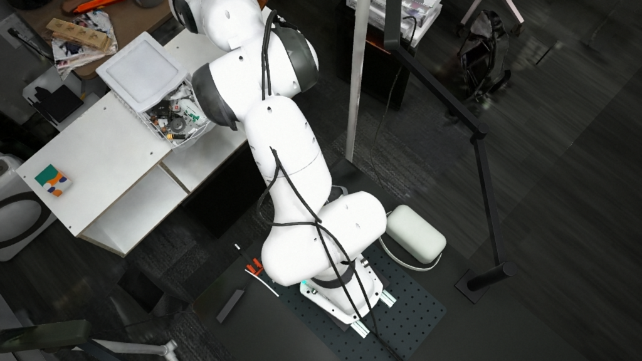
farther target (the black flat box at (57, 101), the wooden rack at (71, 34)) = the black flat box
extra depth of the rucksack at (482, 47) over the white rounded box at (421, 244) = 101 cm
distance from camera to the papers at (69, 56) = 158 cm
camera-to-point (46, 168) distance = 130 cm
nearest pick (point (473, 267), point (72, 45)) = point (473, 267)
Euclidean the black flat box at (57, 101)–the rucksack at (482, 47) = 190 cm
